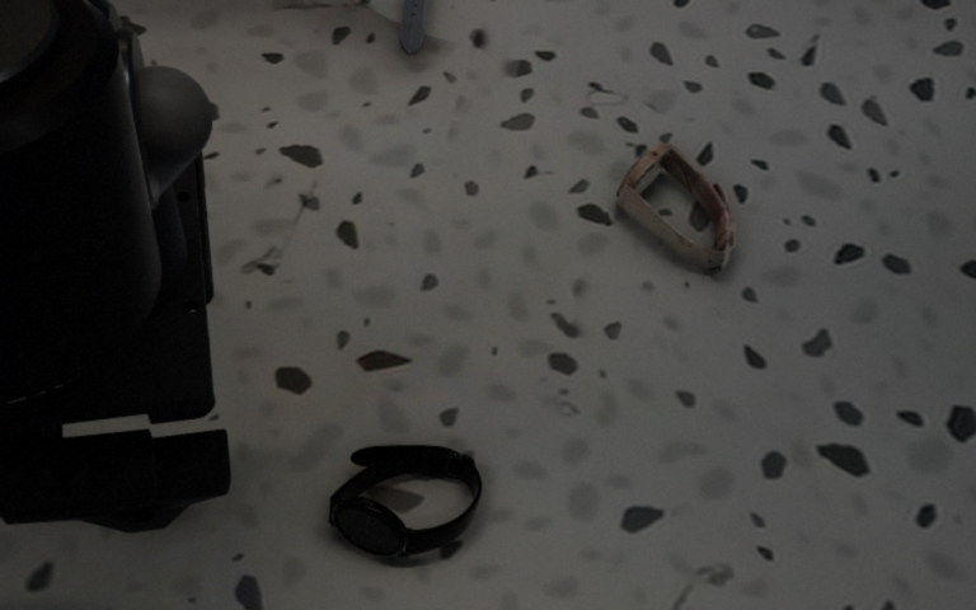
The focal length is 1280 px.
Prompt: How long is the pink wristwatch at x=627, y=200 please, in centimeters?
Response: 6.7 cm

Prompt: Based on this photo, what's the distance between the black wristwatch at x=357, y=520 and the pink wristwatch at x=627, y=200, in centimeters?
Response: 22.7 cm

Prompt: Tell me how wide the pink wristwatch at x=627, y=200 is. Answer in centimeters.
Response: 4.3 cm

Prompt: Would a 4 cm slot accommodate the black wristwatch at x=357, y=520 widthwise?
Response: no

Prompt: What's the z-distance of the pink wristwatch at x=627, y=200 from the camera, in centimeters?
Response: 67.4 cm

